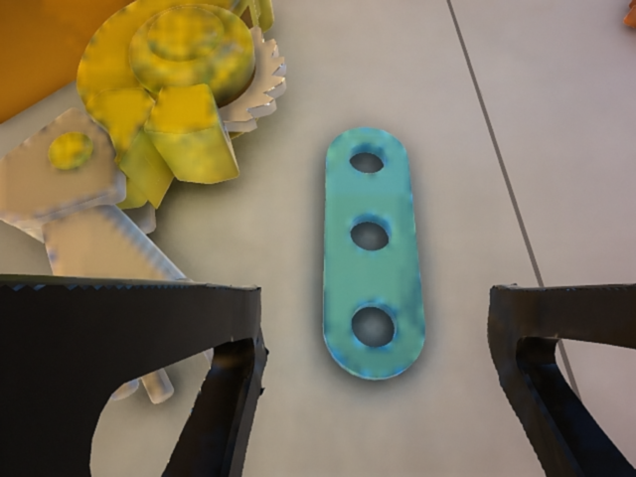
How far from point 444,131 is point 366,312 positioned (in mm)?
95

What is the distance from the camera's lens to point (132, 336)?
2.9cm

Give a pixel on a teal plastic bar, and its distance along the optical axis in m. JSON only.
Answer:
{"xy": [344, 262], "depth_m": 0.143}

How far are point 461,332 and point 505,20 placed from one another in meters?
0.182

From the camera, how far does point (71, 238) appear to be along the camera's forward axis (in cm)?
12.2

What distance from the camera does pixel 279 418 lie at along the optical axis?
0.126 meters

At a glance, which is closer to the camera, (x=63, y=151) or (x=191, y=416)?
(x=191, y=416)

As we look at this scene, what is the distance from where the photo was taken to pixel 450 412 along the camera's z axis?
0.418 ft

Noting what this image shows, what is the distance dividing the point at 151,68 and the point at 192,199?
5.0cm

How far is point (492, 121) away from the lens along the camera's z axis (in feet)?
0.608

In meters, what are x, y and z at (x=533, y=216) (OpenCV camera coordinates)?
(0.088, -0.009, 0.162)

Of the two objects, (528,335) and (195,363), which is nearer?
(528,335)

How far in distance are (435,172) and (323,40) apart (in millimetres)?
98

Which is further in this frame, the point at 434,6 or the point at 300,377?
the point at 434,6

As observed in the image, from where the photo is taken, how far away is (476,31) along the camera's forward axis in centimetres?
21.6

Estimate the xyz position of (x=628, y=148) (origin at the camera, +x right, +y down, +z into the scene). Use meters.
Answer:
(0.140, -0.041, 0.179)

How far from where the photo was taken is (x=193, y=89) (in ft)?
0.451

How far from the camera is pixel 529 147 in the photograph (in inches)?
7.03
